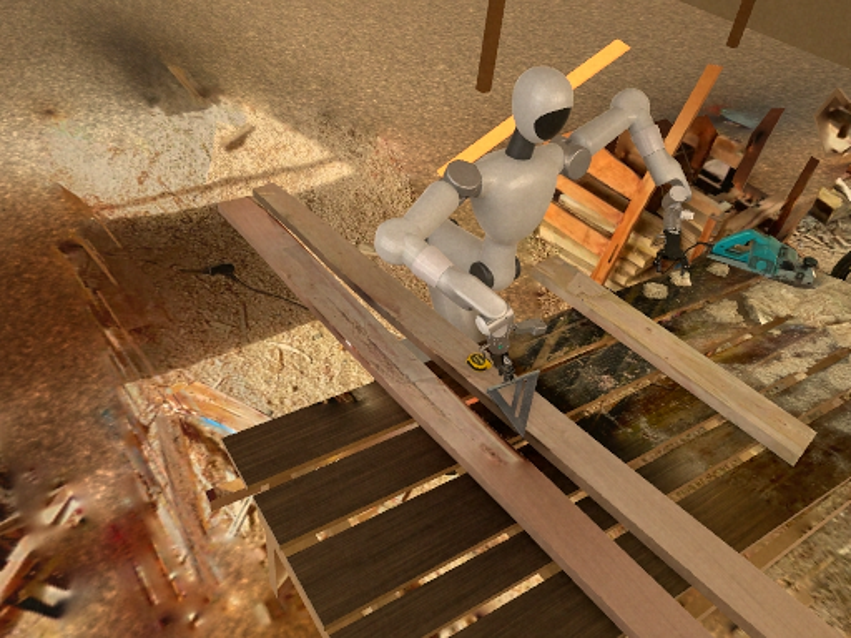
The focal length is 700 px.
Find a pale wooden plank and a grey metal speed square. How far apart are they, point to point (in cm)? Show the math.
Pale wooden plank: pixel (720, 394), depth ≈ 205.4 cm
Grey metal speed square: pixel (529, 392), depth ≈ 197.6 cm
Offset in the image plane ≈ 57.6 cm
Depth offset = 205.4 - 197.6 = 7.8 cm
Straight-line distance = √(offset in the image plane² + depth offset²) = √(57.6² + 7.8²) = 58.1 cm
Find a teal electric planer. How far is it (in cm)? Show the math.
Position in the image: (790, 263)
Edges: (752, 270), (765, 234)
Size in pixels = √((765 - 752)² + (270 - 234)²) = 38 px
True size ≈ 14.6 cm
Distance from the camera = focal length · true size / size in pixels = 700 · 14.6 / 38 = 268.9 cm
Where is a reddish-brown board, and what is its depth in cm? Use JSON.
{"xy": [511, 490], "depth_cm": 172.3}
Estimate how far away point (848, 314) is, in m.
2.435
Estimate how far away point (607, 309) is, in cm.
231.1
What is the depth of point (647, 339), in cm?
221.3
